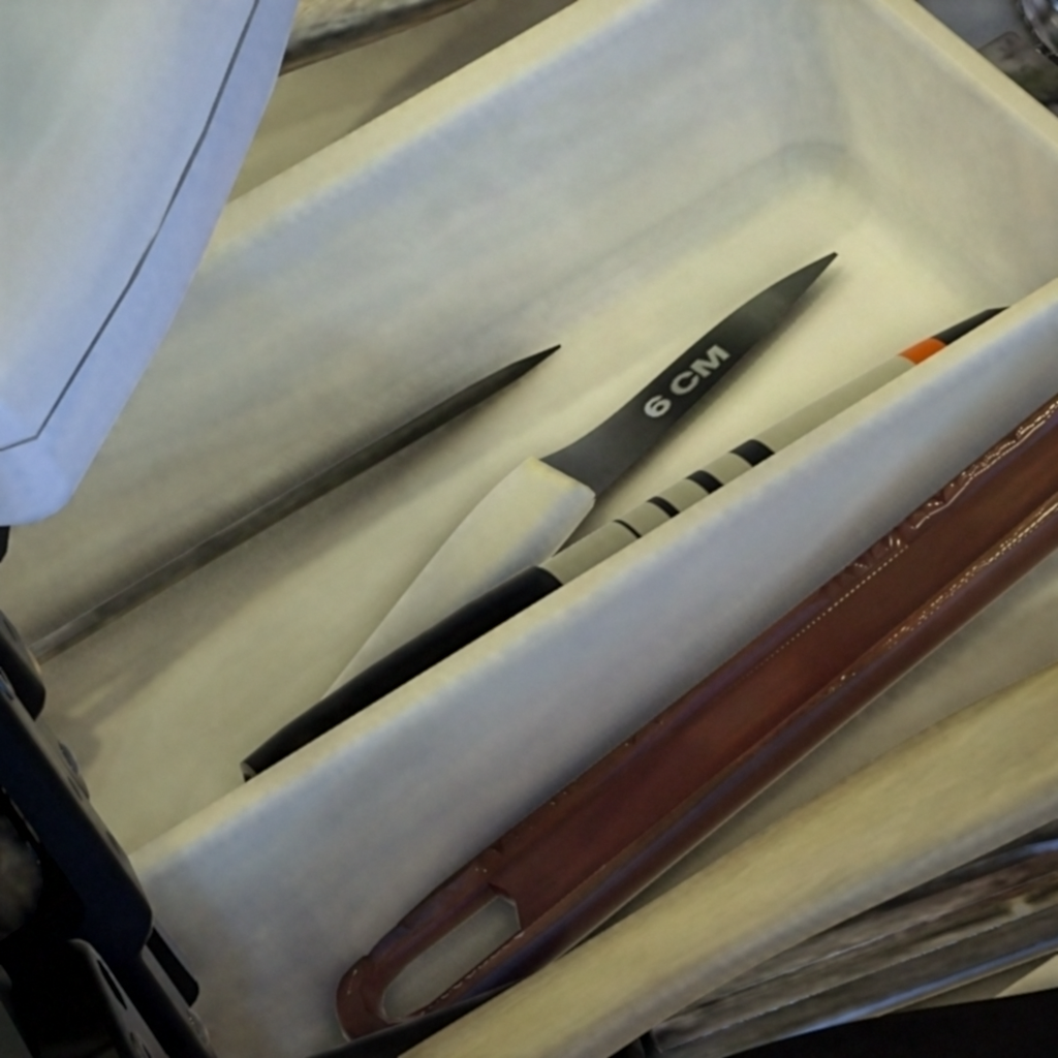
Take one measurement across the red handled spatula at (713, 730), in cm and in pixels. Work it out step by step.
Real size ≈ 1.8 cm
Edge pixels: (684, 693), (761, 791)
Size in the image = √((761 − 684)² + (791 − 693)²) = 125 px
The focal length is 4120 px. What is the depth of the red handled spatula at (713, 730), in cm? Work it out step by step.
Distance = focal length × real size ÷ size in the image = 4120 × 1.8 ÷ 125 = 59.3 cm
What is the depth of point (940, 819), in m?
0.52
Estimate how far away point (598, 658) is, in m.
0.56
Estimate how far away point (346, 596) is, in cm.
62.2
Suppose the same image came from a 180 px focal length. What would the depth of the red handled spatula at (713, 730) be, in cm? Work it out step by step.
Distance = focal length × real size ÷ size in the image = 180 × 1.8 ÷ 125 = 2.6 cm
